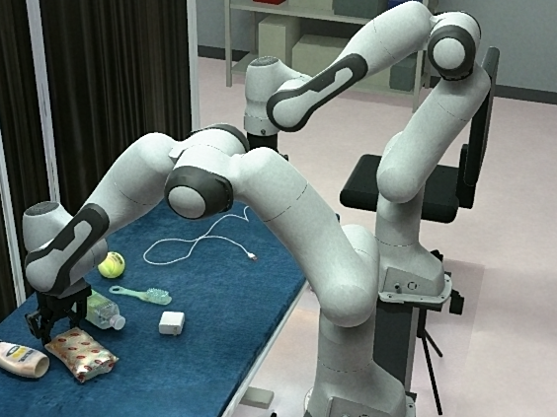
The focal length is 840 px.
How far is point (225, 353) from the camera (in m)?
1.899
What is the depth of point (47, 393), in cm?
175.2
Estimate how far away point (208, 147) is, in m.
1.492
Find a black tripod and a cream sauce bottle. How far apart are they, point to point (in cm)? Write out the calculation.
Black tripod: at (423, 316), depth ≈ 279.8 cm
Cream sauce bottle: at (16, 360), depth ≈ 177.2 cm
Offset across the image ≈ 93.8 cm
Depth offset = 279.8 - 177.2 = 102.6 cm
Distance = sqrt(offset across the image^2 + depth offset^2) = sqrt(93.8^2 + 102.6^2) = 139.0 cm
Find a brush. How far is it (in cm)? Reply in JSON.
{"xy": [151, 294], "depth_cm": 205.4}
